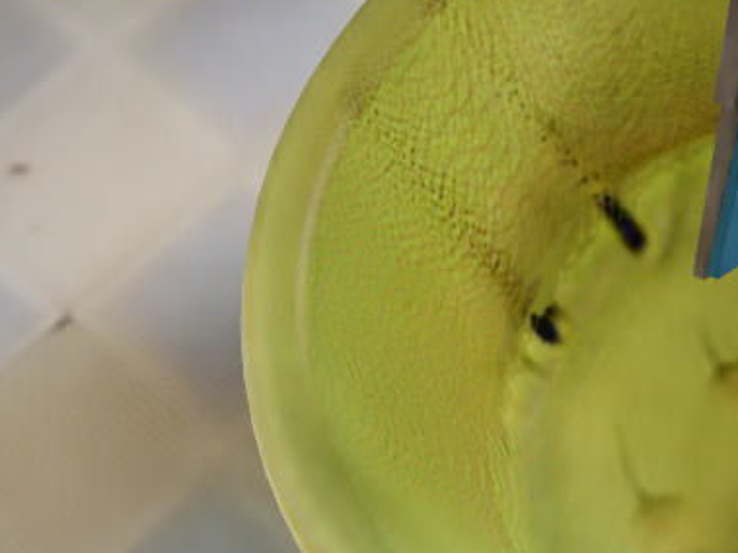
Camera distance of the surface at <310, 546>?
29.8 in

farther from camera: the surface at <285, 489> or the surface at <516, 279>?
the surface at <516, 279>

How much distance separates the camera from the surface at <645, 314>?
35.5 in

